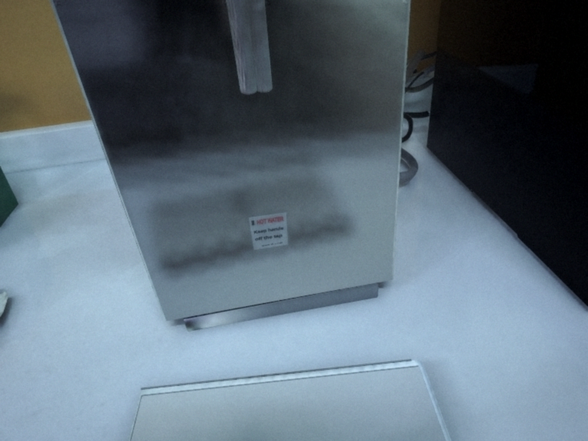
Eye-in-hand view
| measured depth of point (x=408, y=396) | 25.9 cm |
| farther from lens, point (x=365, y=268) or point (x=365, y=162) | point (x=365, y=268) |
| 3D distance between point (x=328, y=177) and point (x=365, y=162) | 2.6 cm |
